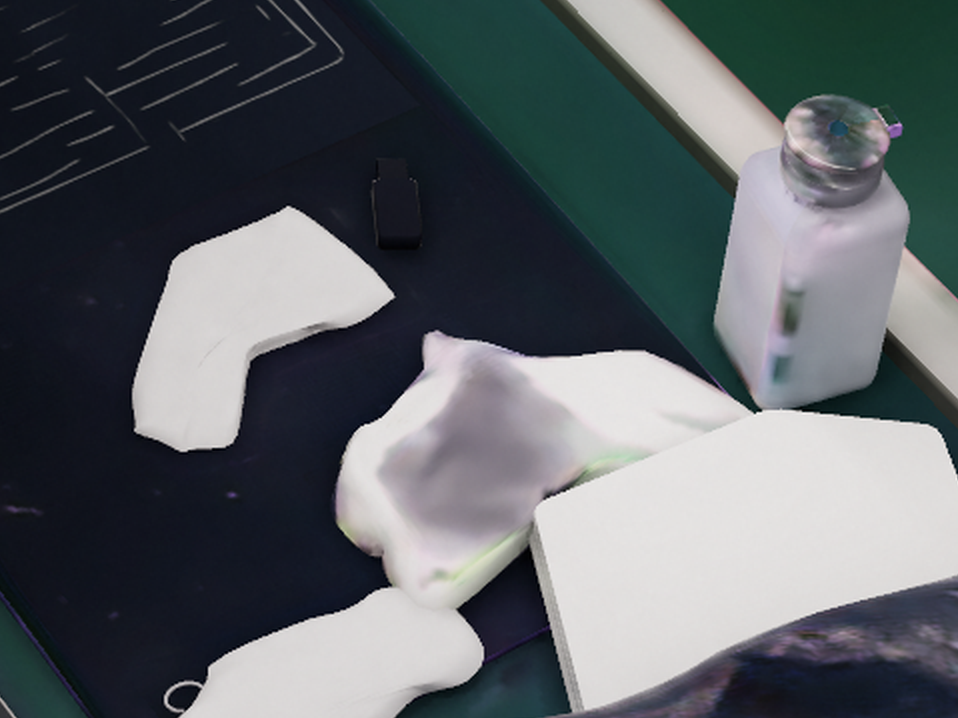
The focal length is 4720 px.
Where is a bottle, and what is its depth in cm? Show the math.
Pixel: (825, 327)
Opposite edges: (724, 267), (891, 304)
Apparent size = √((891 − 724)² + (304 − 267)²) = 171 px
Physical size ≈ 6.7 cm
Depth = focal length × physical size / apparent size = 4720 × 6.7 / 171 = 184.9 cm
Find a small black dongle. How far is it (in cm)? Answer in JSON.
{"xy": [405, 217], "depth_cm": 189.4}
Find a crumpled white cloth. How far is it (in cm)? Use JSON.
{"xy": [537, 435], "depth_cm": 180.8}
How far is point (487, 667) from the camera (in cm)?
175.7
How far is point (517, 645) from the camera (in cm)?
176.2
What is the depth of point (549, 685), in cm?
175.3
